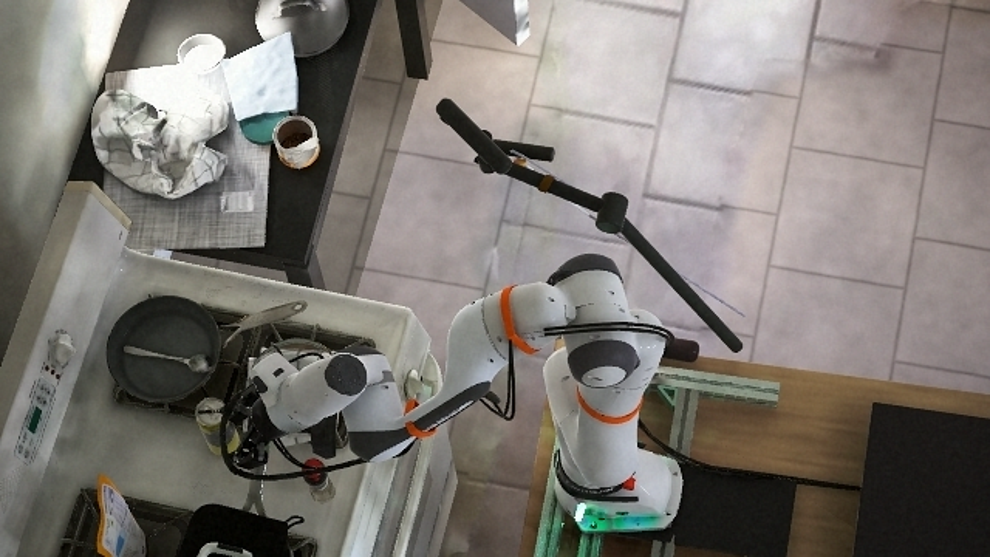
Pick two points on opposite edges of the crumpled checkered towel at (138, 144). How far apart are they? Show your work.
Actual size ≈ 22.0 cm
Endpoints: (94, 145), (205, 143)
Size in the image = √((205 − 94)² + (145 − 143)²) = 111 px
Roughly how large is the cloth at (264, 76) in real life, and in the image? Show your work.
Actual size ≈ 13.9 cm
Endpoints: (227, 83), (296, 72)
Size in the image = √((296 − 227)² + (83 − 72)²) = 70 px
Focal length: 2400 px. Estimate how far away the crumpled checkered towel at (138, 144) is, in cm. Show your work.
Distance from the camera = focal length × actual size ÷ size in the image = 2400 × 22.0 ÷ 111 = 475.7 cm
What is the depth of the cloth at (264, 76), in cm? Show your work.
Distance from the camera = focal length × actual size ÷ size in the image = 2400 × 13.9 ÷ 70 = 476.6 cm
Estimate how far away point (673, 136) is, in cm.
551.9
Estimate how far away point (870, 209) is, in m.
5.410
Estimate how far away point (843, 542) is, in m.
4.314
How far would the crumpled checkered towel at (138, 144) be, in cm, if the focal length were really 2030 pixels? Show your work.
Distance from the camera = focal length × actual size ÷ size in the image = 2030 × 22.0 ÷ 111 = 402.3 cm
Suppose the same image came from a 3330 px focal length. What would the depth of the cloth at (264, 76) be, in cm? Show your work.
Distance from the camera = focal length × actual size ÷ size in the image = 3330 × 13.9 ÷ 70 = 661.2 cm
